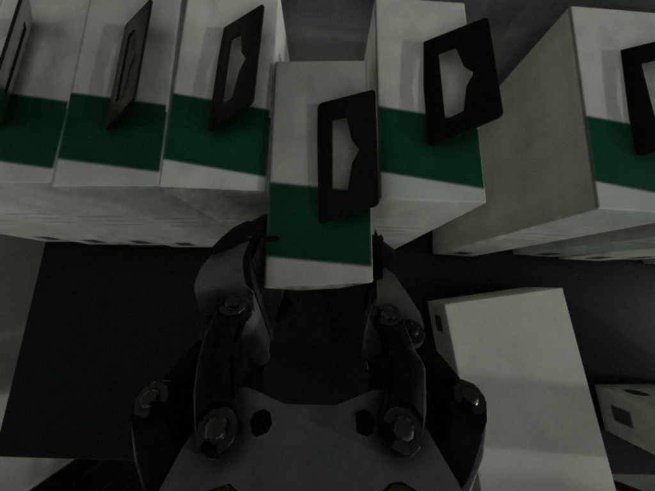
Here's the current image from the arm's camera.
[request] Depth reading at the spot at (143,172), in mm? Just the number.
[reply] 100
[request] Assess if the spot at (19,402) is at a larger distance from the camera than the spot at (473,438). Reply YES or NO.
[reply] YES
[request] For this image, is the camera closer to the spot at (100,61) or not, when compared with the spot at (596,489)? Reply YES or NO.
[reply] YES
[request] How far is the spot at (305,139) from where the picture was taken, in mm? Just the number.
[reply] 101
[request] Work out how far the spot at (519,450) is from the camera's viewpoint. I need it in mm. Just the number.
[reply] 183
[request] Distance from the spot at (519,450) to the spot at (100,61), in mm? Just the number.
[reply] 351
